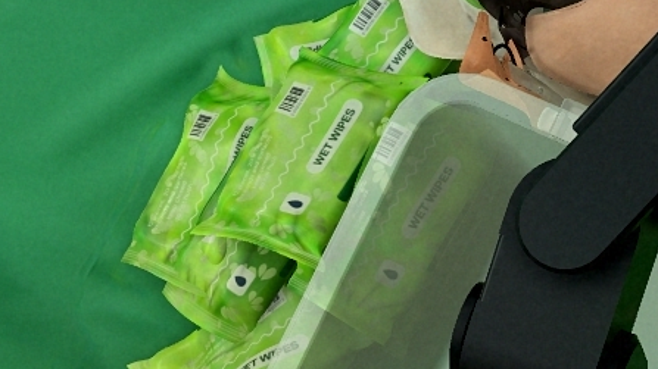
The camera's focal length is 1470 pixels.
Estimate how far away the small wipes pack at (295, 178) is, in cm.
92.5
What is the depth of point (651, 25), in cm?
85.2
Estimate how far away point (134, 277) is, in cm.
97.9
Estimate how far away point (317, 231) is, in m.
0.851
